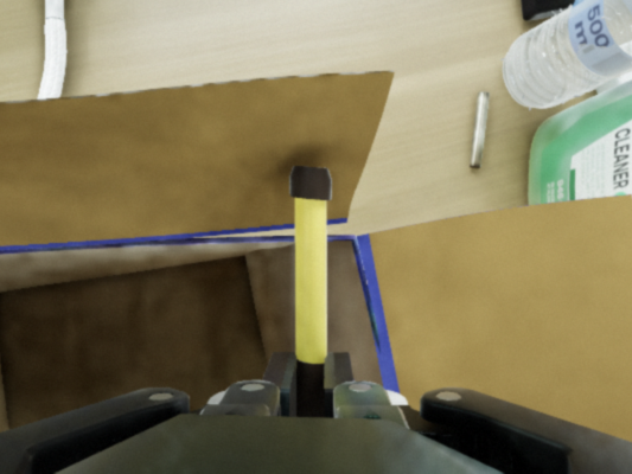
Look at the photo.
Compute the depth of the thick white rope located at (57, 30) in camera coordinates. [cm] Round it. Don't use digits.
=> forty centimetres
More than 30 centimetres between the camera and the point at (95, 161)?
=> no
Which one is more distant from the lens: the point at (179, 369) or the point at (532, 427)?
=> the point at (179, 369)
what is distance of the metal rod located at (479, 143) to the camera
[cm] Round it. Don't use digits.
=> fifty centimetres
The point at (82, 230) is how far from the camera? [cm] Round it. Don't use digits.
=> eighteen centimetres
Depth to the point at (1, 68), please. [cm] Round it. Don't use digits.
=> forty-one centimetres
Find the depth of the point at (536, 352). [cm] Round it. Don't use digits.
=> twenty centimetres
